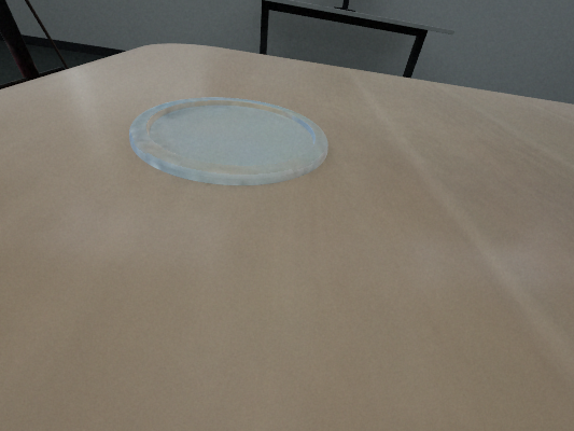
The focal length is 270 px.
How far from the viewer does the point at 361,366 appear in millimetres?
44

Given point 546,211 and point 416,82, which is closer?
point 546,211

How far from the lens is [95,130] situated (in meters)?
0.099

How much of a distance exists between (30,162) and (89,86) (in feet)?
0.242

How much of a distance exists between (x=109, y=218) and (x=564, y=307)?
0.353 feet

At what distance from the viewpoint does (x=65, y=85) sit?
0.428 feet

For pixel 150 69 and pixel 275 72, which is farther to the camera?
pixel 275 72

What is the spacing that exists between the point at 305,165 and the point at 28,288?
0.235ft

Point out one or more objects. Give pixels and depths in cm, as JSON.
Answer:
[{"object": "round disc", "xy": [252, 148], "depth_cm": 9.9}]

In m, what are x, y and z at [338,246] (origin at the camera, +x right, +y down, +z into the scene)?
(0.013, 0.008, 0.066)

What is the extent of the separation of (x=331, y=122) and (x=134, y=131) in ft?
0.288

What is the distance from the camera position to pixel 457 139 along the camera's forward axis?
0.140 m

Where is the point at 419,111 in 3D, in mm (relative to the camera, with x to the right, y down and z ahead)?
(89, -69, 175)

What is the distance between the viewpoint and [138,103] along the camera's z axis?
0.124m

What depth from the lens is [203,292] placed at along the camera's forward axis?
0.053m

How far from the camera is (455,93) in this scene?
0.241m

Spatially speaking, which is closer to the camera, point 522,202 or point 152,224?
point 152,224

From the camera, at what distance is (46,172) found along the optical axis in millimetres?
77
